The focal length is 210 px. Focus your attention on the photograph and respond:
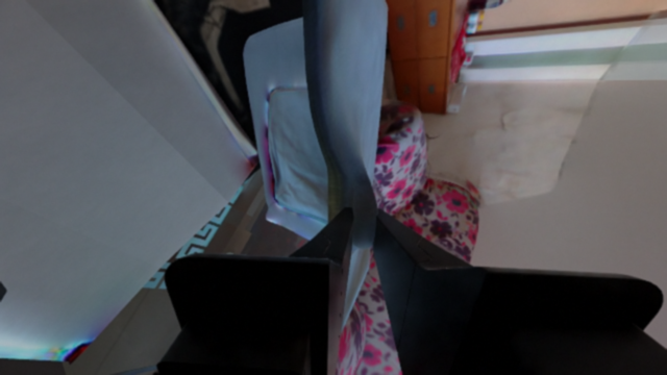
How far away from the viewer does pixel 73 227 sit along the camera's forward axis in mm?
174

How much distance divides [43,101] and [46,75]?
17mm

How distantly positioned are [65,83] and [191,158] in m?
0.097

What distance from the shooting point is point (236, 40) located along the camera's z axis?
0.275 meters

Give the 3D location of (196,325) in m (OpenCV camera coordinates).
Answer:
(-0.025, 0.026, 0.040)

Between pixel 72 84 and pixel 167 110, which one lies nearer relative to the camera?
pixel 72 84

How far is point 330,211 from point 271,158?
6.65 inches

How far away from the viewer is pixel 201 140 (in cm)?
23.9

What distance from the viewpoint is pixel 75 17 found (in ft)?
0.484

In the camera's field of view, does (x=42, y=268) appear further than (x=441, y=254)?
Yes

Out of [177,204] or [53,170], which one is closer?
[53,170]

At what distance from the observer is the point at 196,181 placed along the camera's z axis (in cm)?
24.0

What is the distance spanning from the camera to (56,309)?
0.585ft

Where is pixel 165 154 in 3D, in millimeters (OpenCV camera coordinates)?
(-164, -32, 208)

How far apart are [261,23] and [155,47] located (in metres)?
0.157

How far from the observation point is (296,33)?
0.185m

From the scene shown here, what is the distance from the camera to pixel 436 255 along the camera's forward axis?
61 millimetres
